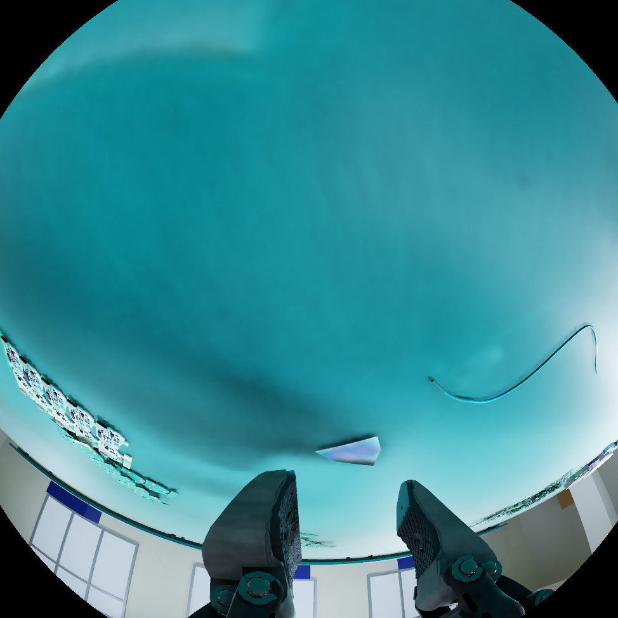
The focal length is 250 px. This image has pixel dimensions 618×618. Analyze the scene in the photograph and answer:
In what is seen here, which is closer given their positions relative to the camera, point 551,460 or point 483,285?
point 483,285

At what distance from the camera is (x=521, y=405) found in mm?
80

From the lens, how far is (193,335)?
0.061 m

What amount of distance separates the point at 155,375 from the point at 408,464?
0.118 metres

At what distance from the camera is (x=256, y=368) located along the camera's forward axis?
6.7 cm

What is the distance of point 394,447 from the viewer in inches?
3.55

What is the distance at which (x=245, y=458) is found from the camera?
98 mm

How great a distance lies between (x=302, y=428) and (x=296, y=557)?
0.056 m

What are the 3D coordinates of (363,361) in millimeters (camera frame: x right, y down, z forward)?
(14, 14, 64)

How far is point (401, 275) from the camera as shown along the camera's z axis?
0.052m

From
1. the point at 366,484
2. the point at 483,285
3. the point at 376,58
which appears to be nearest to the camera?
the point at 376,58

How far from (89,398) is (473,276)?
0.519 ft

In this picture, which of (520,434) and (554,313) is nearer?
(554,313)

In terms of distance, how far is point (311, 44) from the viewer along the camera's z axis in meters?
0.028

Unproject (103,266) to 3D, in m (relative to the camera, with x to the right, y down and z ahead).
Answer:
(-0.054, -0.011, 0.051)

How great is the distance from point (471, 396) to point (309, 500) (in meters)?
0.124

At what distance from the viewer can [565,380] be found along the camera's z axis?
0.243 feet
